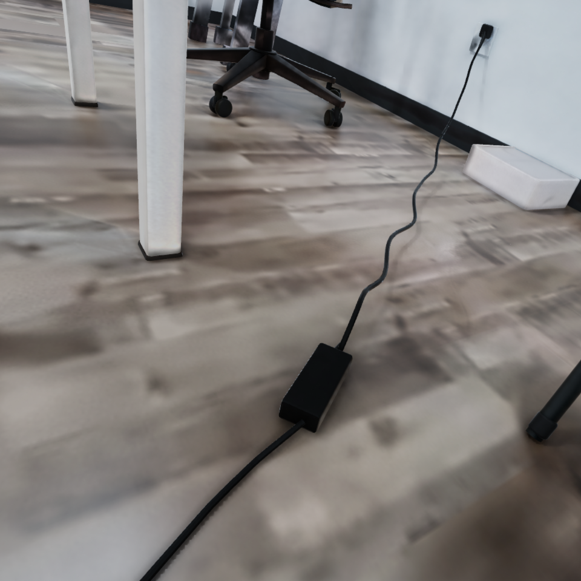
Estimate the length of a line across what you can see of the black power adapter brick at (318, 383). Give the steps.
Real size ≈ 4.9 cm
Edges: (299, 374), (336, 393)
Size in pixels = √((336 − 299)² + (393 − 374)²) = 42 px
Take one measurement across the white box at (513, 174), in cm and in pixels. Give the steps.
Real size ≈ 32.0 cm
Edges: (469, 153), (568, 202)
Size in pixels = √((568 − 469)² + (202 − 153)²) = 110 px
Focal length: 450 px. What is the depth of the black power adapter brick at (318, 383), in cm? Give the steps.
Depth = focal length × real size ÷ size in pixels = 450 × 4.9 ÷ 42 = 52.5 cm
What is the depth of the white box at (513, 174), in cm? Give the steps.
Depth = focal length × real size ÷ size in pixels = 450 × 32.0 ÷ 110 = 130.9 cm
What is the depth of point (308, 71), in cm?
165.6
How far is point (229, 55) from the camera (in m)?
1.50
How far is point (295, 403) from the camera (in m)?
0.47
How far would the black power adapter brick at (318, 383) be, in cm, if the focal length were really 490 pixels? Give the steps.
Depth = focal length × real size ÷ size in pixels = 490 × 4.9 ÷ 42 = 57.2 cm
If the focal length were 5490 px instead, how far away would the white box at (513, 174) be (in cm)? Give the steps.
Depth = focal length × real size ÷ size in pixels = 5490 × 32.0 ÷ 110 = 1597.1 cm
